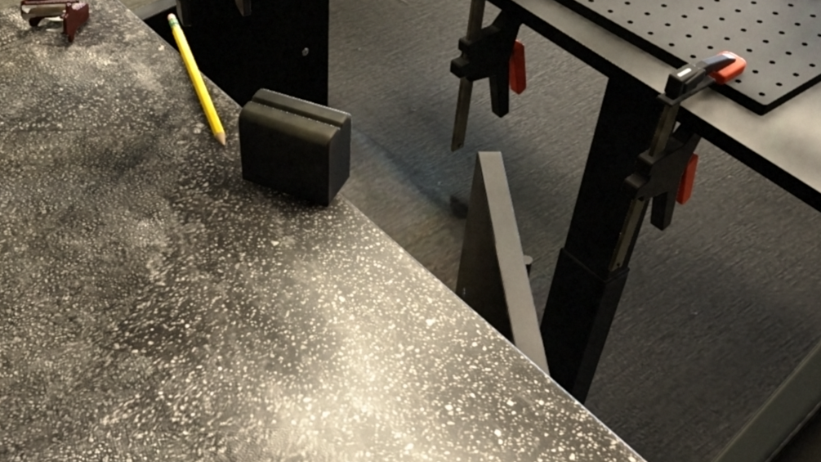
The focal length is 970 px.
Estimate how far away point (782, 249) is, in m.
1.862
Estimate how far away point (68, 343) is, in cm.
60.5
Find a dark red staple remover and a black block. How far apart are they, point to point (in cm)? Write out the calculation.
Dark red staple remover: pixel (42, 10), depth: about 83.9 cm
Black block: pixel (316, 152), depth: about 65.5 cm
Gap in the image plane: about 28.1 cm
Depth gap = 83.9 - 65.5 = 18.4 cm
Straight-line distance = sqrt(gap in the image plane^2 + depth gap^2) = sqrt(28.1^2 + 18.4^2) = 33.6 cm
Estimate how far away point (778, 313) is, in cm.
175.2
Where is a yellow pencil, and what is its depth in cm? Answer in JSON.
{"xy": [178, 36], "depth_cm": 82.3}
